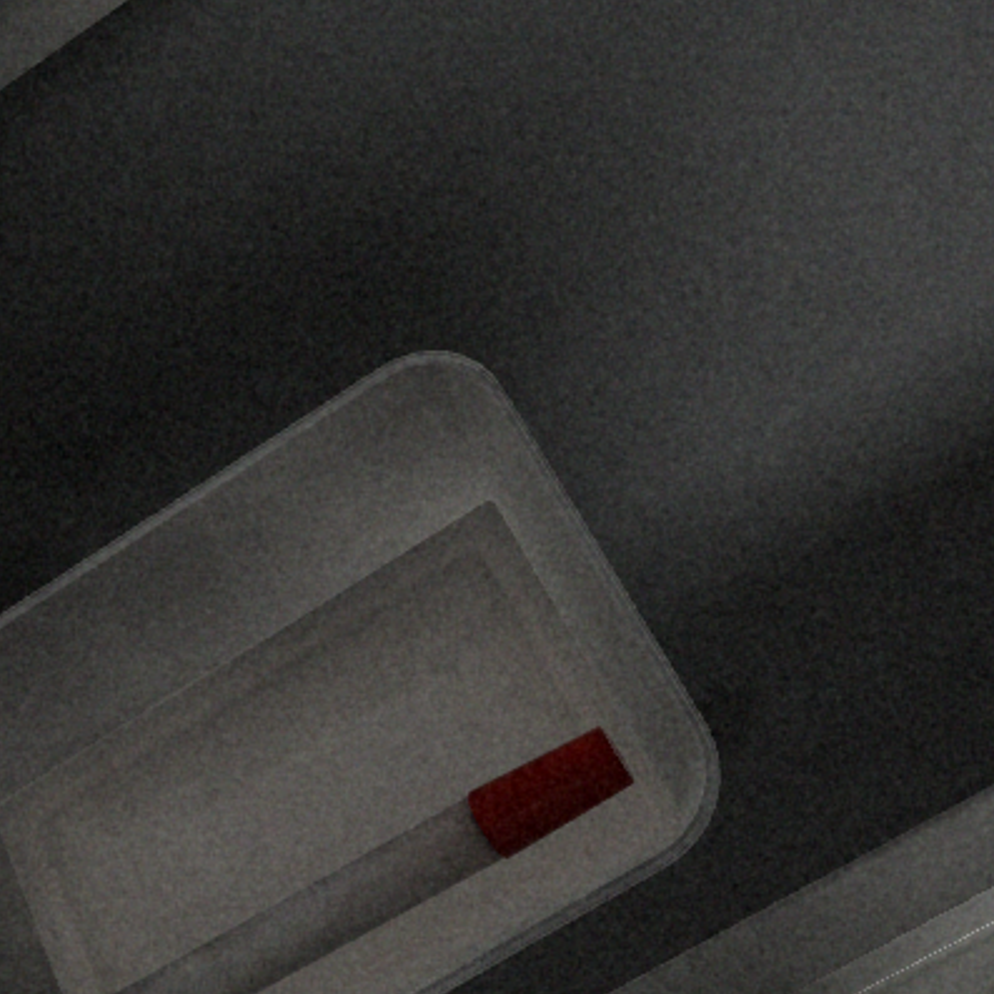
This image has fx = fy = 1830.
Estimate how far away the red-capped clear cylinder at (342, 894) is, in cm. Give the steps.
Physical size ≈ 1.4 cm
Endpoints: (330, 872), (365, 933)
Size in the image = sqrt((365 - 330)^2 + (933 - 872)^2) = 70 px
Depth = focal length * physical size / size in the image = 1830 * 1.4 / 70 = 36.6 cm
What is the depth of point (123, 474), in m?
0.45
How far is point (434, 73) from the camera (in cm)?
44.8
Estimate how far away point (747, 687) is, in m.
0.37
